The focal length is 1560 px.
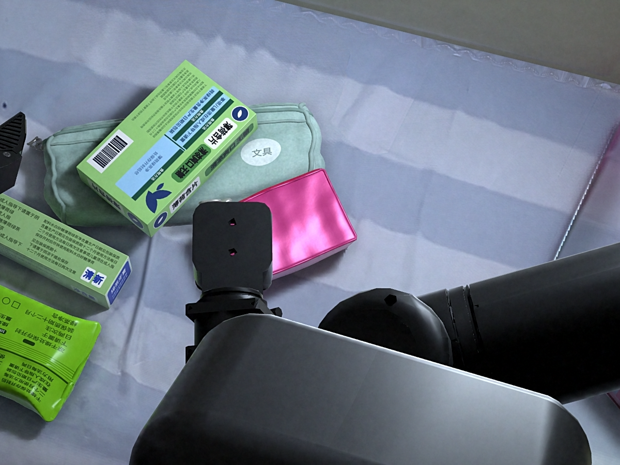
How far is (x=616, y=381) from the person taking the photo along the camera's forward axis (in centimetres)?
80.7

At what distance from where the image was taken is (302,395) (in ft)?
1.711

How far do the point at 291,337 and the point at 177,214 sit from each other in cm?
67.0

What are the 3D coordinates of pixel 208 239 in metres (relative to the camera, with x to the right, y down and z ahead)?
(-0.061, 0.004, 0.940)

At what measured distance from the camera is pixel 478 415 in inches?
20.93

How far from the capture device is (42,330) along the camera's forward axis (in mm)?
1171

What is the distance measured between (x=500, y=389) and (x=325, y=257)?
66.6 centimetres

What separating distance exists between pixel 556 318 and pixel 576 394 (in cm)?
4.5

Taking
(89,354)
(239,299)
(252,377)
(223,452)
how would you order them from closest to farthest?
(223,452)
(252,377)
(239,299)
(89,354)

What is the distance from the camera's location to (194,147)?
1191 millimetres

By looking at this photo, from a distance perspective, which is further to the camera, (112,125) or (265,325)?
(112,125)

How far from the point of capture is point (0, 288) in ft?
3.881

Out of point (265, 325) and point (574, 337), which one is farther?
point (574, 337)

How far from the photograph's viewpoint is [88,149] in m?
1.220

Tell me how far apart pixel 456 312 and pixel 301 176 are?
1.327 feet

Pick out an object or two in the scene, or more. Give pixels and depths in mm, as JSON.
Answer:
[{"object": "long green carton", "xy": [84, 273], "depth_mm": 1182}, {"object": "green flat medicine box", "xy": [143, 184], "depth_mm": 1180}]

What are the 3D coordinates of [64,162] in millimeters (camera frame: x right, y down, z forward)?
(-191, -54, 1215)

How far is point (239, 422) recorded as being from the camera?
501 millimetres
